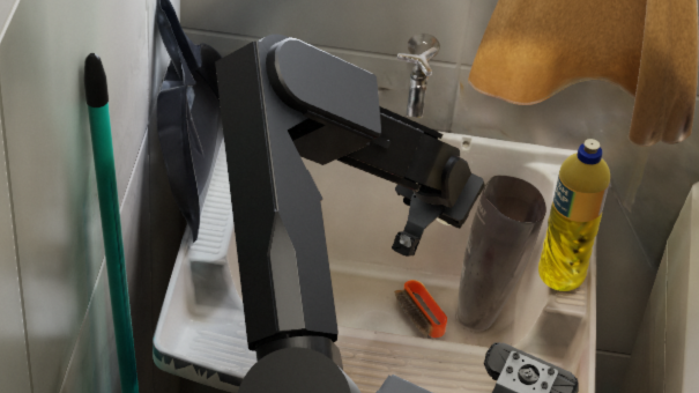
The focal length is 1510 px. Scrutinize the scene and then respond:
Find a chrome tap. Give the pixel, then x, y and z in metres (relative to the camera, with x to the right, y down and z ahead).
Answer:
(421, 88), at (0.094, -0.141, 1.986)

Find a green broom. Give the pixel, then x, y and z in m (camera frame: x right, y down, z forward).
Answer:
[102, 157], at (-0.261, -0.041, 1.590)

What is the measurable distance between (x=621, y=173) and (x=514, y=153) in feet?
0.518

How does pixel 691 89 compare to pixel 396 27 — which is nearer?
pixel 691 89

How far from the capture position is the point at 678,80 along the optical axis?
1883 millimetres

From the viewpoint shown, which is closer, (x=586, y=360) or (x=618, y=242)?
(x=586, y=360)

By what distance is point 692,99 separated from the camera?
1903mm

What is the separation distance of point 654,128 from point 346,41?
43.8cm

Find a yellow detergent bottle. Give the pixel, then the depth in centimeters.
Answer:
(577, 206), 187.2 centimeters

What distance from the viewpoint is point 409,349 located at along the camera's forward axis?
2.007m

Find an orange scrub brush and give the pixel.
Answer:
(411, 303)

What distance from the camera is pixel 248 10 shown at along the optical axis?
206.2cm

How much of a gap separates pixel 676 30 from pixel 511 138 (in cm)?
37.2

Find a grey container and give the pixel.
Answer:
[492,244]

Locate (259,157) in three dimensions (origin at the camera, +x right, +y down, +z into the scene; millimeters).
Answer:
(-95, -41, 1594)

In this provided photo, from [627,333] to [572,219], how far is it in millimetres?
581

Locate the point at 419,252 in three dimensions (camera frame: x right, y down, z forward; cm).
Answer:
(10.7, 8.5, 230.3)

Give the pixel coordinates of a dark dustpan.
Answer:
(198, 121)

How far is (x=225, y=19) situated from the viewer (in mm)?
2076

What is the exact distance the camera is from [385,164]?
1.788 m

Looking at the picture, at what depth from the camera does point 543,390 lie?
4.852 feet

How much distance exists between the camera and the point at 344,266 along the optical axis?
7.643 ft
